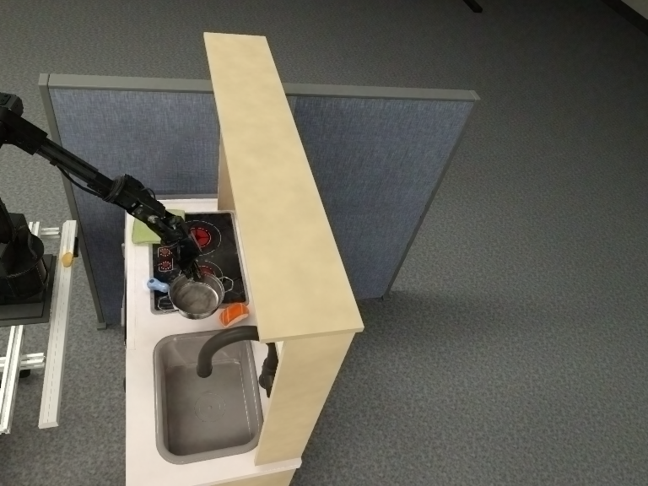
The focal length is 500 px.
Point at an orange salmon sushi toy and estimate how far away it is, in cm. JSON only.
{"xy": [233, 314], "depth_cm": 99.1}
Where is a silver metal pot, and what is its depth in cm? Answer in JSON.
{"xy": [187, 294], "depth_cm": 95.2}
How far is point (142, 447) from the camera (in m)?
0.821
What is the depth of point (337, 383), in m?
1.670
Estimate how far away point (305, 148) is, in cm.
129.2
